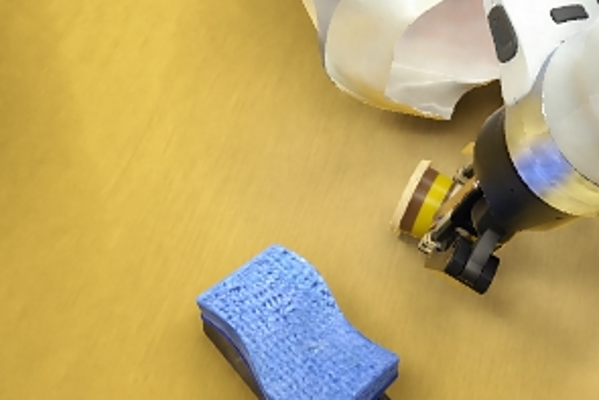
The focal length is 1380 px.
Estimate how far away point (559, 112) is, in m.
0.659
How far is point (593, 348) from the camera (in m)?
0.845
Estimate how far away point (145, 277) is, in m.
0.849
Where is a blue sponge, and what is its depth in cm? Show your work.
Location: (295, 358)
Endpoints: (254, 379), (336, 302)
Apparent size = √((336 - 254)² + (379 - 302)²) = 112 px
Real size ≈ 6.4 cm
Distance from the camera = focal length × real size / apparent size = 1380 × 6.4 / 112 = 78.9 cm
